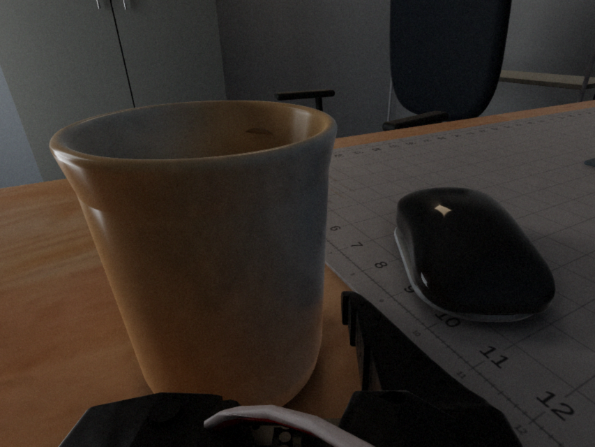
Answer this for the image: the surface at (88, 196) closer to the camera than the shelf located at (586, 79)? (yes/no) yes
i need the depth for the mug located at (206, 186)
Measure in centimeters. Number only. 8.1
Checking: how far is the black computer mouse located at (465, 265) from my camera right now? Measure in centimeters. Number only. 16.5
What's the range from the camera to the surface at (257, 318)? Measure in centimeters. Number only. 10.4
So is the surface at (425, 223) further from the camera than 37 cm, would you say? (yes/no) no
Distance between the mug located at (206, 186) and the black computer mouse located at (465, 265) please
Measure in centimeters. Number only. 13.1
